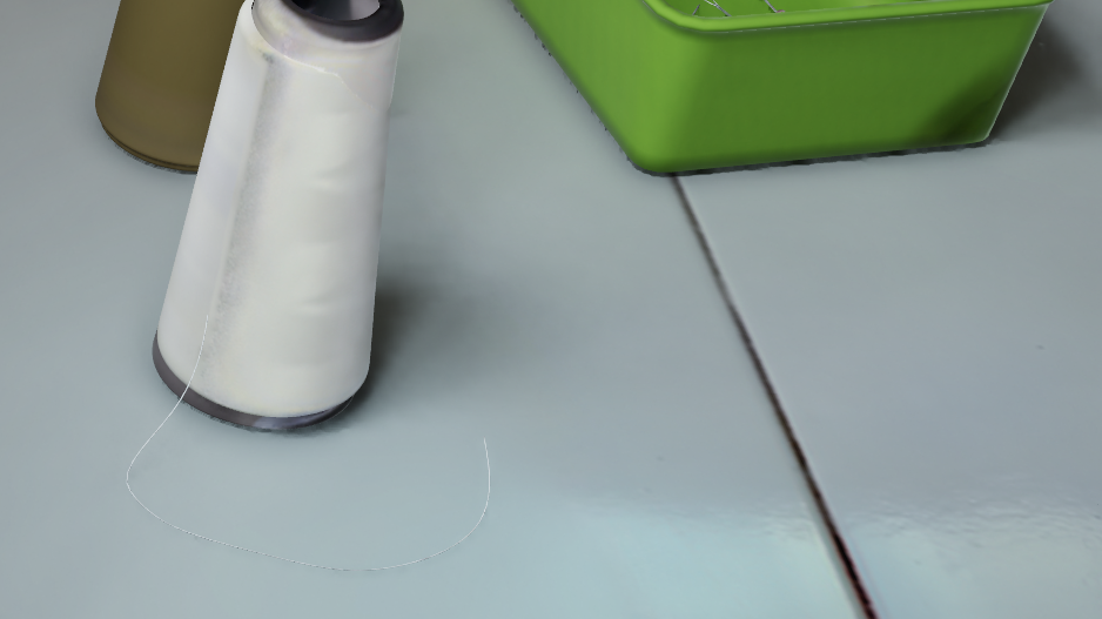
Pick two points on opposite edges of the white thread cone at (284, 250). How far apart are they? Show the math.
Actual span ≈ 4.6 cm
Edge pixels: (184, 225), (377, 275)
Apparent span = √((377 - 184)² + (275 - 225)²) = 199 px
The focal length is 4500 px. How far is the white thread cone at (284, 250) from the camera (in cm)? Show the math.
Distance = focal length × actual span / apparent span = 4500 × 4.6 / 199 = 104.0 cm
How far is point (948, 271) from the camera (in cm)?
116.0
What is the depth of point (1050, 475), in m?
1.095
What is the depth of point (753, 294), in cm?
113.5
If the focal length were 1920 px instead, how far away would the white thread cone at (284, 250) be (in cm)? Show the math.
Distance = focal length × actual span / apparent span = 1920 × 4.6 / 199 = 44.4 cm
